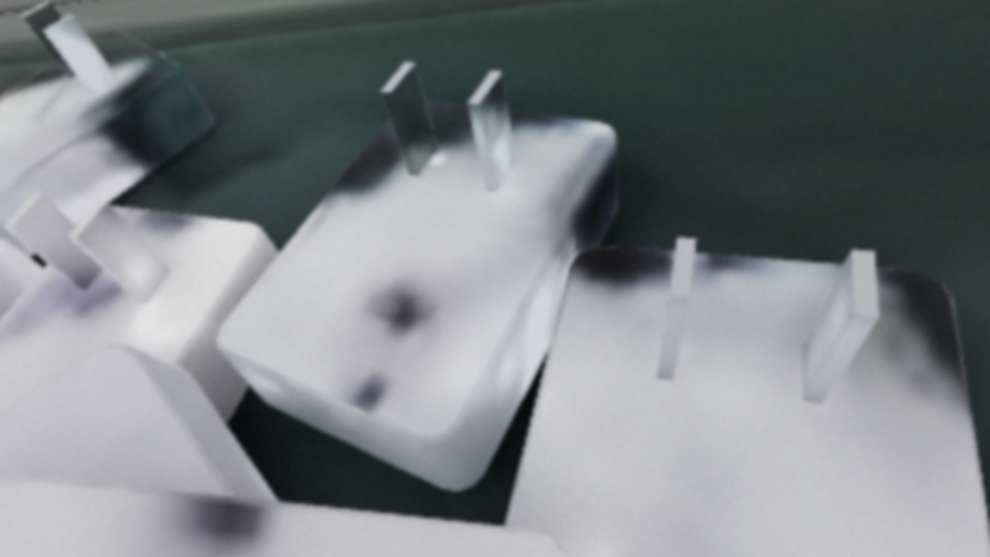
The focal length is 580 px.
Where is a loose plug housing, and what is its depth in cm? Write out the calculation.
Pixel: (383, 339)
Edges: (335, 434), (505, 98)
Apparent size = sqrt((505 - 335)^2 + (434 - 98)^2) = 377 px
Actual size: about 4.7 cm
Distance = focal length * actual size / apparent size = 580 * 4.7 / 377 = 7.2 cm
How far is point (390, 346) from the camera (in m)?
0.069
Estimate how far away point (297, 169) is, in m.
0.118
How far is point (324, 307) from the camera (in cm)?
7.5
